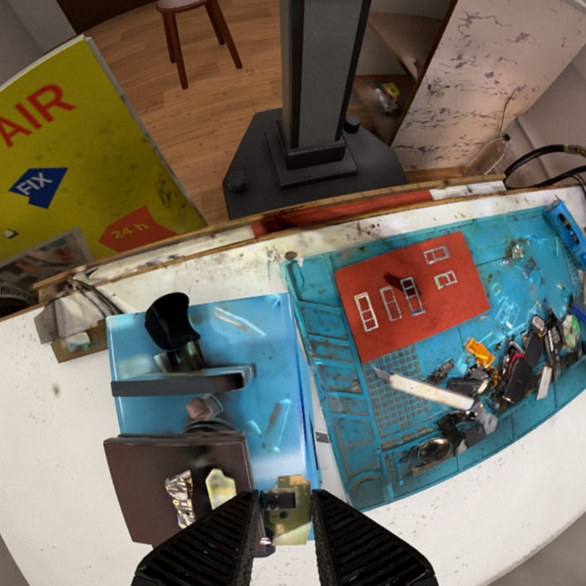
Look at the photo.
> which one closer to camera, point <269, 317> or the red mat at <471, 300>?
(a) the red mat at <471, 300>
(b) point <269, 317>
(b) point <269, 317>
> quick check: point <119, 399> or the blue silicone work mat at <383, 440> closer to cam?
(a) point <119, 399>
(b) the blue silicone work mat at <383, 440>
(a) point <119, 399>
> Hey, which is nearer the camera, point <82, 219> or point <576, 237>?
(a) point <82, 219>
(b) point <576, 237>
(b) point <576, 237>
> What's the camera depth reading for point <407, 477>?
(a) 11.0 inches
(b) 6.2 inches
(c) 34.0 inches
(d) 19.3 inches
(a) 11.0 inches
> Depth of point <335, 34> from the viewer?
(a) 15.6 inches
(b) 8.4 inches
(a) 15.6 inches
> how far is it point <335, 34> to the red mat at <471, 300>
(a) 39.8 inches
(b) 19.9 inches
(b) 19.9 inches
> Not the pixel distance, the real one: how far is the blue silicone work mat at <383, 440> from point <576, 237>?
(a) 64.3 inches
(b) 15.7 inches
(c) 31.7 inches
(b) 15.7 inches
